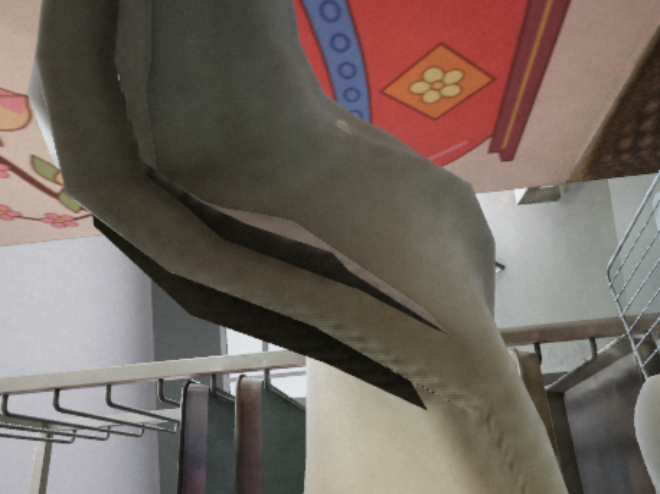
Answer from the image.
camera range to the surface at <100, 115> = 5.1 centimetres.
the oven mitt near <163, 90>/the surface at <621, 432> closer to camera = The oven mitt near <163, 90>.
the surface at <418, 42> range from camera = 42.9 centimetres.
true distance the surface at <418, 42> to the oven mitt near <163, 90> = 41.3 centimetres.
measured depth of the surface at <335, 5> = 39.4 centimetres.
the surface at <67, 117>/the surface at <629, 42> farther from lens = The surface at <629, 42>.
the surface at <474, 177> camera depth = 63.9 centimetres.
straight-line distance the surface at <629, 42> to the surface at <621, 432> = 81.7 centimetres.
